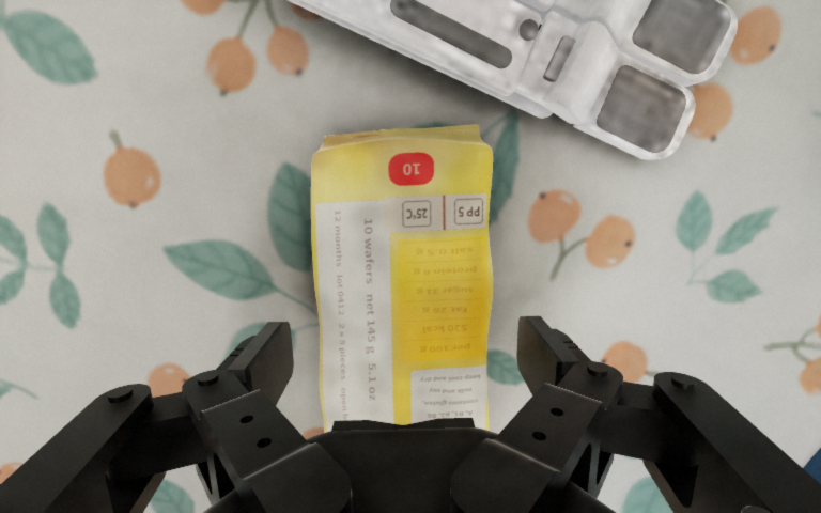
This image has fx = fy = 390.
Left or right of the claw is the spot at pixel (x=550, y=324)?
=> right
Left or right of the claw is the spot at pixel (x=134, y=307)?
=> left
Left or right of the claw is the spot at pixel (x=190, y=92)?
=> left
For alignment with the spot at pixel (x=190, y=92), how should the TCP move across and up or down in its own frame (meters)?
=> Go 0.087 m to the left and 0.094 m up.
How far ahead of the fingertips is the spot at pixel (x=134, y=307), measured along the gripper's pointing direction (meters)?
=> 0.028 m.
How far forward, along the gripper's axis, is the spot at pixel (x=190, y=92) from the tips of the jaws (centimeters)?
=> 2.9 cm in the pointing direction.
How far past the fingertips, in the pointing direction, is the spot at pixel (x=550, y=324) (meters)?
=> The spot at pixel (x=550, y=324): 0.028 m.
